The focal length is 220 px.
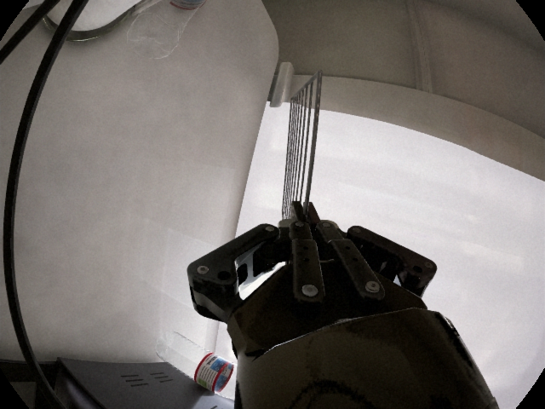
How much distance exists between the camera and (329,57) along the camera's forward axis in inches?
22.16

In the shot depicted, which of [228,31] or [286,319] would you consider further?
[228,31]

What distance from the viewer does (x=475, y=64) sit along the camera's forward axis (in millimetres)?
390

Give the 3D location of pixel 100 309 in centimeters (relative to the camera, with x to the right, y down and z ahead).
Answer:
(-21.8, 13.4, 19.5)

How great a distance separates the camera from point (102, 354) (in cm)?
18.7

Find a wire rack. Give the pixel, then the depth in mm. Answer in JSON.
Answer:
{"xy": [312, 158], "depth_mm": 131}

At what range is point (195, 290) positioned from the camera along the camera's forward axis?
3.38 inches

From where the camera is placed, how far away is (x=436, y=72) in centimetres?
44.7

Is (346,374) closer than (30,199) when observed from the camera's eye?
Yes

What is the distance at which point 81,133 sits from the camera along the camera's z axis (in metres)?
0.151

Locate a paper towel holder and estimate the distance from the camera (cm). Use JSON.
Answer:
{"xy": [117, 25], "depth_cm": 13.3}

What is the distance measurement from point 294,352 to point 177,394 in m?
0.306

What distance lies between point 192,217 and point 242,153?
0.628 feet

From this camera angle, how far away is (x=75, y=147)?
149 mm

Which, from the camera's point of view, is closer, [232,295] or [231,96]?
[232,295]

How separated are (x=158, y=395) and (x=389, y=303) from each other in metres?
0.289

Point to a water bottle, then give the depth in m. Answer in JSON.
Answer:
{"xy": [186, 359], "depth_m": 0.270}

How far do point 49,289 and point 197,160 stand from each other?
11.21 inches

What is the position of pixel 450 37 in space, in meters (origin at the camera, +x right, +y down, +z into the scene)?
(0.621, -0.585, 0.419)

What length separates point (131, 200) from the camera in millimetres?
233
